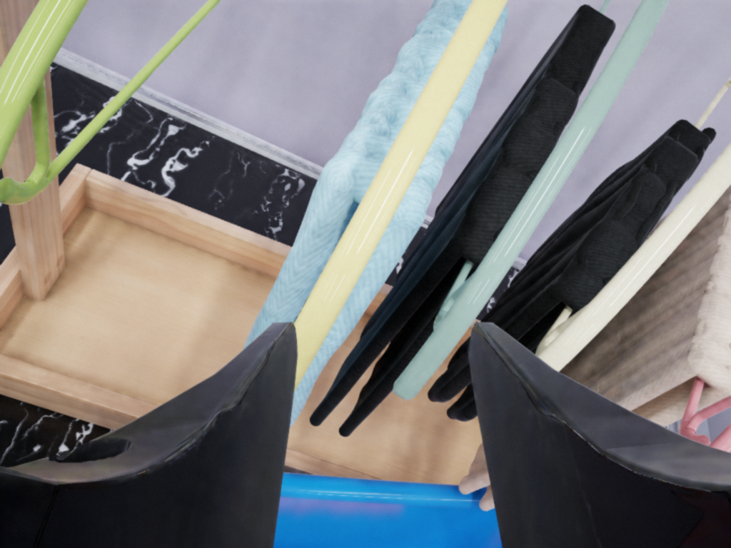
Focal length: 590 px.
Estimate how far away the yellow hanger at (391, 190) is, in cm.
18.5
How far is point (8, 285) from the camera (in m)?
0.531
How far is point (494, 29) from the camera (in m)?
0.377
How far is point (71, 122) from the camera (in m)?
0.717
